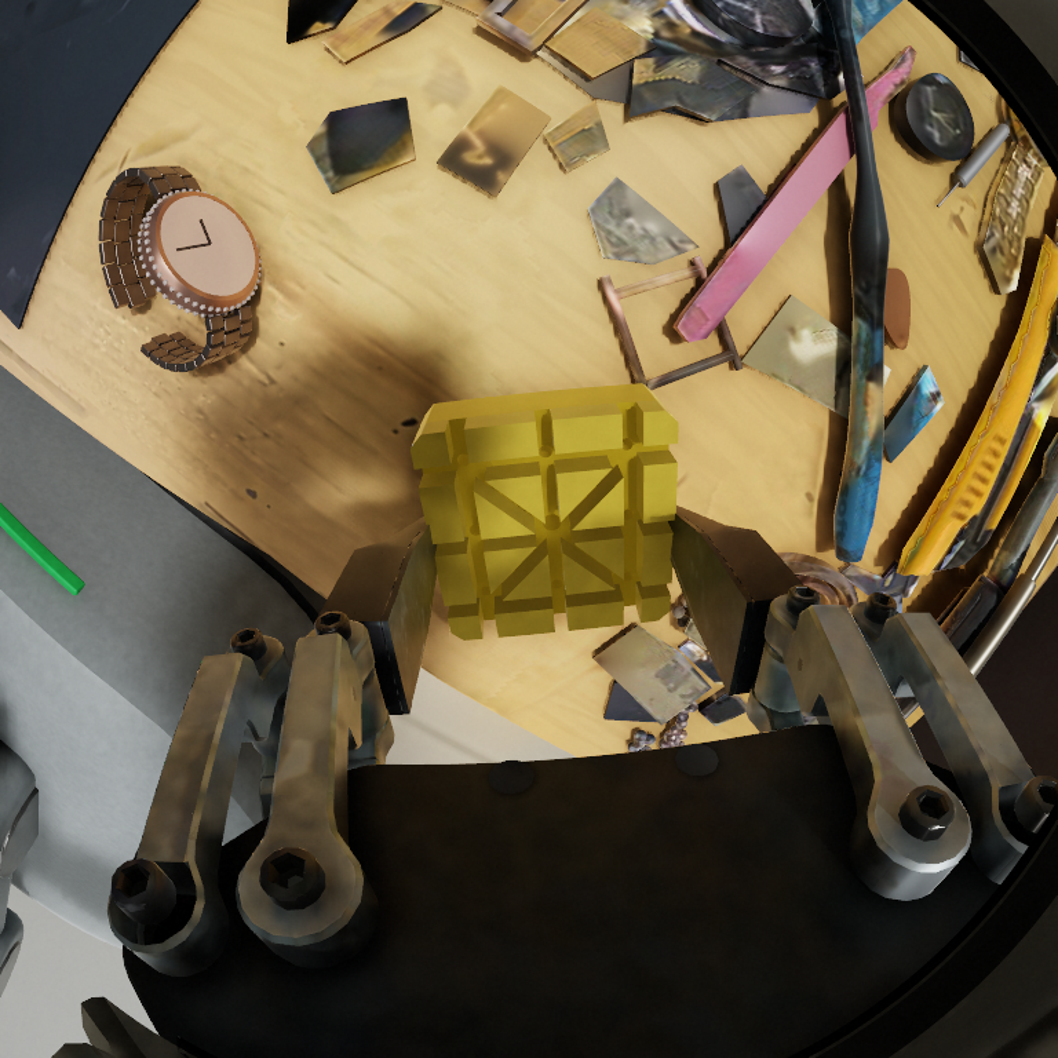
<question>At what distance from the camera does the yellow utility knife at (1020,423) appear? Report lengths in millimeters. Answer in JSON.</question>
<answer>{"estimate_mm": 145}</answer>
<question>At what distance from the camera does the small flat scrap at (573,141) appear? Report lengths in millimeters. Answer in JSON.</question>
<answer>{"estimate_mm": 120}</answer>
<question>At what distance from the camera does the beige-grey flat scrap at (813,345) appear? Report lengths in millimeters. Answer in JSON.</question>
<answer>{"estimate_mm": 144}</answer>
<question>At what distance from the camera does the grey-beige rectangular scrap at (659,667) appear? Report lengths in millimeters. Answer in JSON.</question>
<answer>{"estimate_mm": 190}</answer>
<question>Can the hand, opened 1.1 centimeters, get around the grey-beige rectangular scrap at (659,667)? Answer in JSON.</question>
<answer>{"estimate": false}</answer>
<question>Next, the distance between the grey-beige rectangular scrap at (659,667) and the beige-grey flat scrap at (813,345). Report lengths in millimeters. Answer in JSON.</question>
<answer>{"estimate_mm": 123}</answer>
